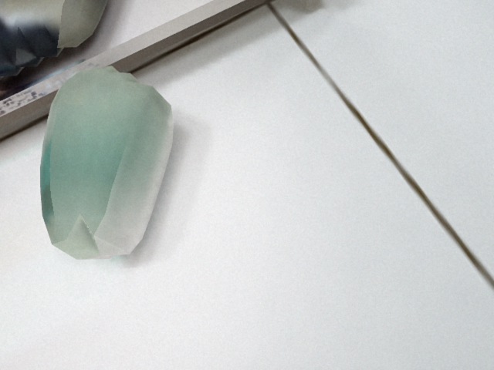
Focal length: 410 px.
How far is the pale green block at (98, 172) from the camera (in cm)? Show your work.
True size: about 14.4 cm
Edge pixels: (77, 259), (124, 72)
Size in the image = sqrt((124 - 77)^2 + (259 - 72)^2) = 193 px
Depth = focal length * true size / size in the image = 410 * 14.4 / 193 = 30.6 cm
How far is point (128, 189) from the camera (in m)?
0.30
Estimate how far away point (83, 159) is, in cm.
28.4
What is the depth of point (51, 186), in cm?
28.1
